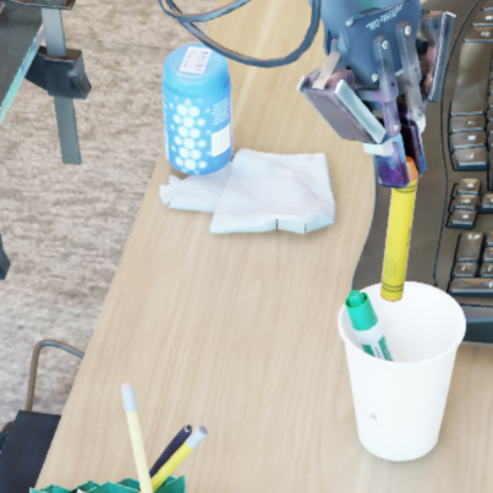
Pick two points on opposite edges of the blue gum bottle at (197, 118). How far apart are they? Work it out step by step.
Physical span ≈ 10.9 cm
Opposite edges: (194, 44), (200, 174)
Span in pixels = √((200 - 194)² + (174 - 44)²) = 130 px
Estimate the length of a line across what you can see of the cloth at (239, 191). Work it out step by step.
Physical span ≈ 14.2 cm
Opposite edges: (160, 191), (332, 191)
Span in pixels = 332 - 160 = 172 px
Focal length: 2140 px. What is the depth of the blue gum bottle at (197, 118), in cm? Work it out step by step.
Depth = focal length × physical span / span in pixels = 2140 × 10.9 / 130 = 179.4 cm
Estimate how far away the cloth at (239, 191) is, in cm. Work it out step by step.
Depth = focal length × physical span / span in pixels = 2140 × 14.2 / 172 = 176.7 cm
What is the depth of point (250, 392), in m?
1.585
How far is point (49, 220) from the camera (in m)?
2.918
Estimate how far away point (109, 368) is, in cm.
160.0
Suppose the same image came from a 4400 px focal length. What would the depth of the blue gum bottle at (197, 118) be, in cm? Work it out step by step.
Depth = focal length × physical span / span in pixels = 4400 × 10.9 / 130 = 368.9 cm
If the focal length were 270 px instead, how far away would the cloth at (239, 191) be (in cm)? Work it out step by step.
Depth = focal length × physical span / span in pixels = 270 × 14.2 / 172 = 22.3 cm
